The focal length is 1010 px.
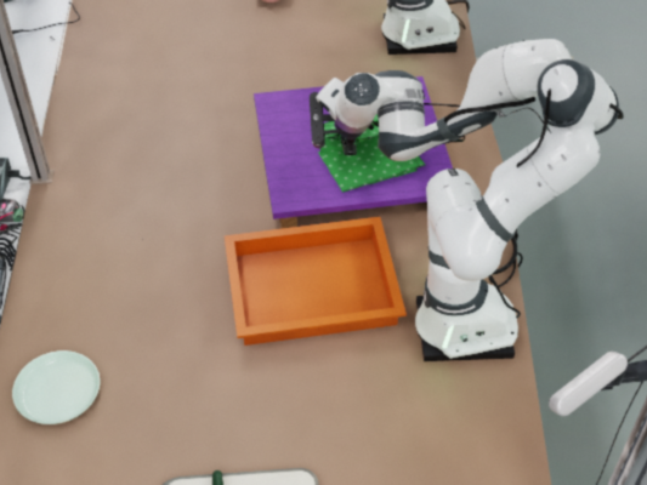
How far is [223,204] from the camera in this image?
2.52 meters

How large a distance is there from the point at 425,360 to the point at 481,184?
56.6 centimetres

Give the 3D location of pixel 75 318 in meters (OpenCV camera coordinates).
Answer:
(-0.563, 0.173, 2.296)

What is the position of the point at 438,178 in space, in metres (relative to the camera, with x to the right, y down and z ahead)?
(0.230, -0.127, 2.017)

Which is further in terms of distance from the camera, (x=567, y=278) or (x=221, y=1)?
(x=567, y=278)

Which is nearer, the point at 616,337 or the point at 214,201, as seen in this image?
the point at 214,201

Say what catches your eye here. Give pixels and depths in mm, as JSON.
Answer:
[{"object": "tub", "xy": [289, 266], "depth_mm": 2388}, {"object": "light green plate", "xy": [45, 395], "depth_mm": 2158}]

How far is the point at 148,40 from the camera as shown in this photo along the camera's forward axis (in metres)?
2.95

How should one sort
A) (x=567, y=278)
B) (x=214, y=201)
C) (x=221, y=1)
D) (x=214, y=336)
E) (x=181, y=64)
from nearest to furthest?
(x=214, y=336), (x=214, y=201), (x=181, y=64), (x=221, y=1), (x=567, y=278)

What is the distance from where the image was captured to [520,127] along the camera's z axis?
375.3 centimetres

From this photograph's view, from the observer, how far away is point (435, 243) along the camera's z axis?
2052 millimetres

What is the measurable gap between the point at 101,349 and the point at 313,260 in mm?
534

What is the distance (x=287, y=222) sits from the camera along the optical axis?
244.5 cm

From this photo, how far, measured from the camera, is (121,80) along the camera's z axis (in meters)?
2.83

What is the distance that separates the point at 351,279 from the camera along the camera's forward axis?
7.747ft

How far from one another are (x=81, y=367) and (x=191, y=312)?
273 millimetres

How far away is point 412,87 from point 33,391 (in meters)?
1.03

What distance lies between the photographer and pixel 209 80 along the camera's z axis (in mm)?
2834
